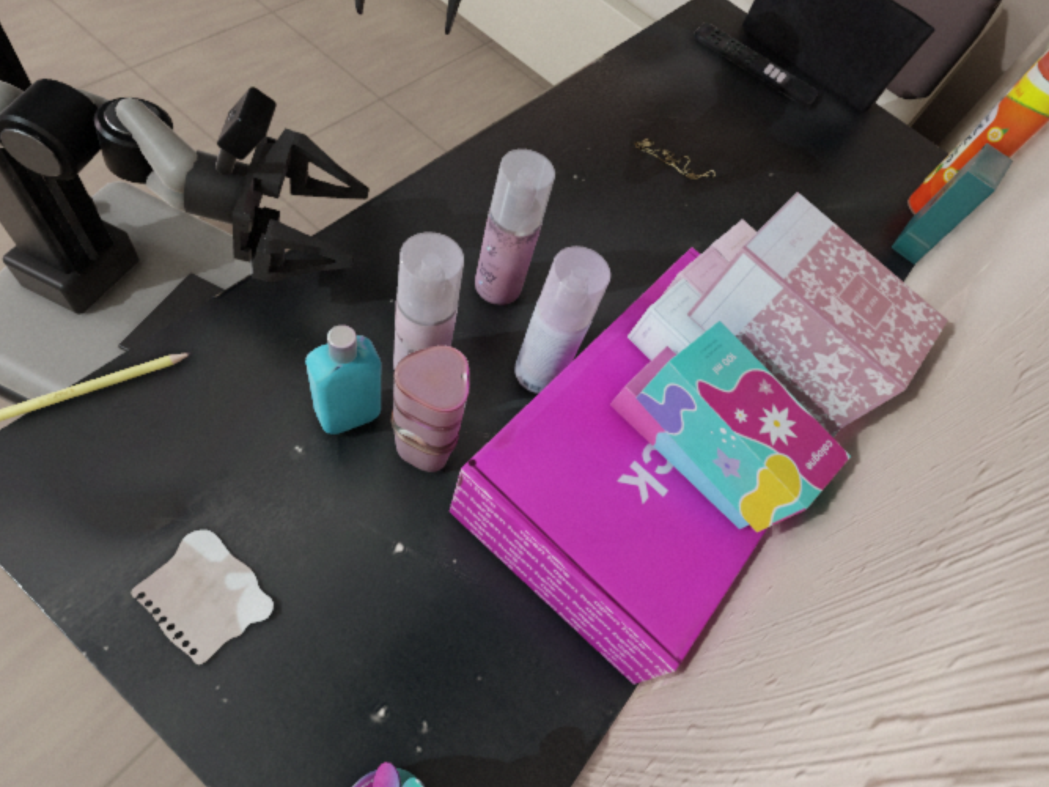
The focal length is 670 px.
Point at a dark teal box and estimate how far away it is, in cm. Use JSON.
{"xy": [950, 200], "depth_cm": 84.2}
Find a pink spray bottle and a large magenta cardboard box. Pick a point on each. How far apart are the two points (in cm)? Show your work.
Pink spray bottle: pixel (494, 276), depth ~ 68.4 cm
Large magenta cardboard box: pixel (651, 583), depth ~ 51.3 cm
Difference across the image ~ 29.5 cm
Depth difference = 68.4 - 51.3 = 17.1 cm
Distance = sqrt(difference across the image**2 + depth difference**2) = sqrt(29.5**2 + 17.1**2) = 34.1 cm
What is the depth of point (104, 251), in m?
1.22
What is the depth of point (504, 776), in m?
0.52
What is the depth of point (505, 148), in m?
0.85
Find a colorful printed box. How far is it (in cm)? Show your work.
Location: (730, 443)
Edge pixels: (673, 357), (811, 502)
Span in pixels = sqrt((811 - 673)**2 + (502 - 357)**2) = 200 px
Actual span ~ 13.8 cm
Distance from the camera = focal length * actual span / span in pixels = 670 * 13.8 / 200 = 46.2 cm
